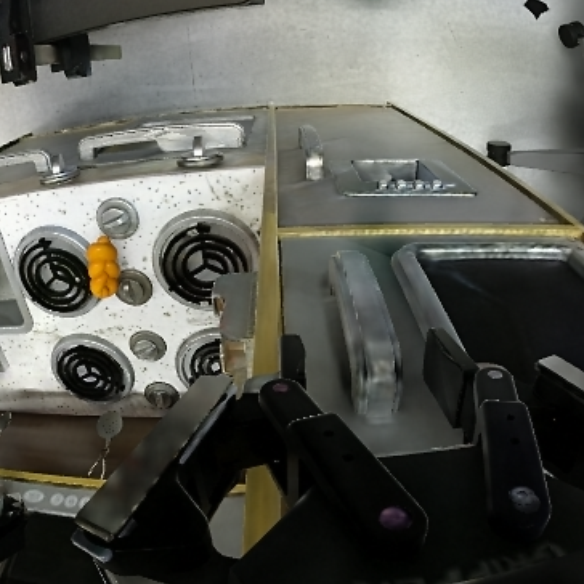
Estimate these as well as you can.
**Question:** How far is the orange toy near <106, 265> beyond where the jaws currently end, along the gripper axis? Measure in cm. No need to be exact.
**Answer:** 34 centimeters

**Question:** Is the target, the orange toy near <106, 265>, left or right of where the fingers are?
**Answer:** Left

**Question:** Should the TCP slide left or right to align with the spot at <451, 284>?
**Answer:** Right

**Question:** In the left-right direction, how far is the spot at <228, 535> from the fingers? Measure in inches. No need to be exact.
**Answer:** Left: 3 inches

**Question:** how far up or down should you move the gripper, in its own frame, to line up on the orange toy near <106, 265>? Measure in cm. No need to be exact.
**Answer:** Down: 6 centimeters

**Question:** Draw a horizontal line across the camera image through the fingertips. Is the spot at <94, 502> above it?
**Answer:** No

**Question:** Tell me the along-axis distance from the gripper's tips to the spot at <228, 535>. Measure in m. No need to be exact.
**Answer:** 0.11 meters

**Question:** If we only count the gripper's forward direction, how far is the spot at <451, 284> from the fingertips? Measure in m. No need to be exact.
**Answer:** 0.09 meters

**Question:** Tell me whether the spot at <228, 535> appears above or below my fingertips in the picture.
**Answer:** Below

